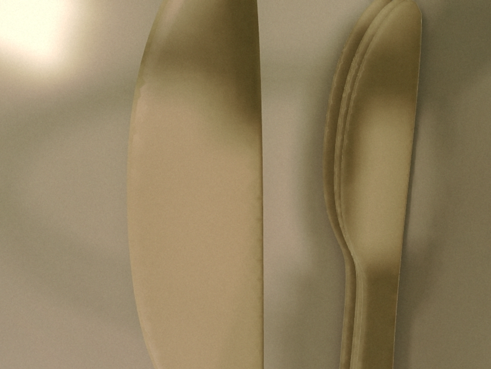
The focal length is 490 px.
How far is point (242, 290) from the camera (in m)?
0.064
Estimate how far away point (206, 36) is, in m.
0.053
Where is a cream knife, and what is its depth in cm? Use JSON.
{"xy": [190, 218], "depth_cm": 6.0}
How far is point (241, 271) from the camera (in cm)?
6.3
